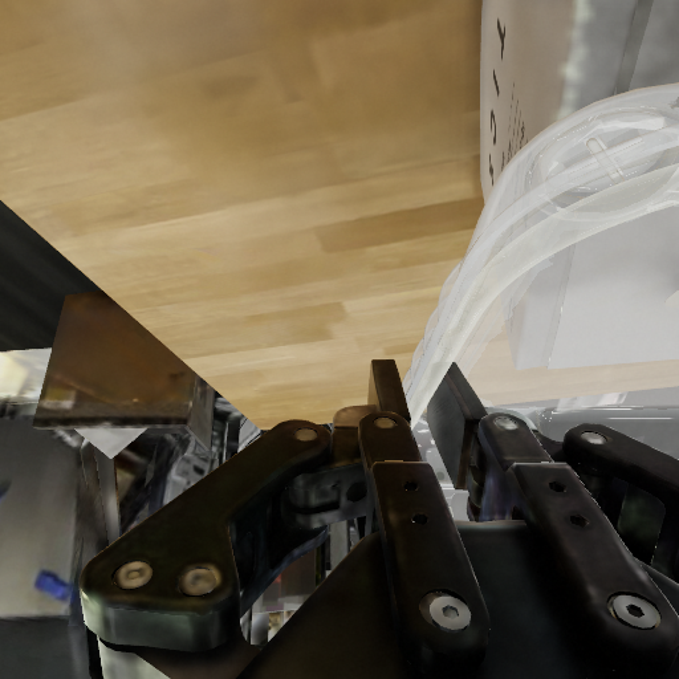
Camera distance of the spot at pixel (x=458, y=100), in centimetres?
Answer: 24.8
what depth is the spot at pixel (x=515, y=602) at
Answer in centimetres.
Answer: 8.3
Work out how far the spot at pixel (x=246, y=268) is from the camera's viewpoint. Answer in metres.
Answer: 0.357
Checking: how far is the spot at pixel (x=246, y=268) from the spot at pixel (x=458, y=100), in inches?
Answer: 6.6
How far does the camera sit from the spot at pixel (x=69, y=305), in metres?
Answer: 1.646
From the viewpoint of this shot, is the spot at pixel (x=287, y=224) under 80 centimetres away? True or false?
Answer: True.
